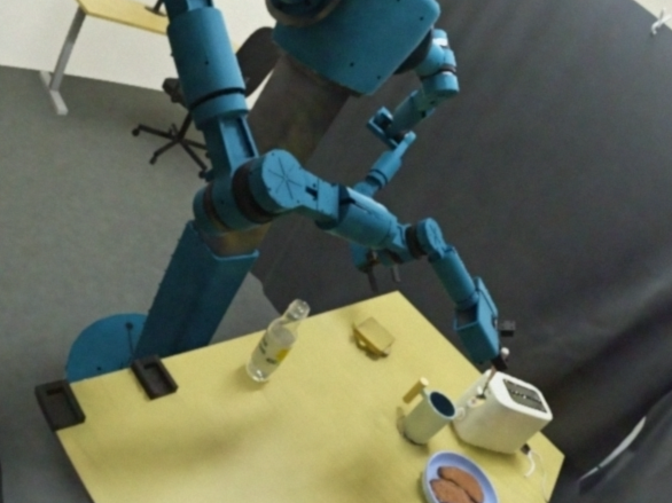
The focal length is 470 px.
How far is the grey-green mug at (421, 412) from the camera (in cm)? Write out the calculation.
True size ≈ 12.5 cm
Edge pixels: (403, 431), (441, 393)
Apparent size = √((441 − 403)² + (431 − 393)²) = 54 px
Depth = focal length × true size ÷ apparent size = 470 × 12.5 ÷ 54 = 108.8 cm
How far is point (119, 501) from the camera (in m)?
0.537
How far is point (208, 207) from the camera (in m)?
0.574
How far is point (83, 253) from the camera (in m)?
1.813
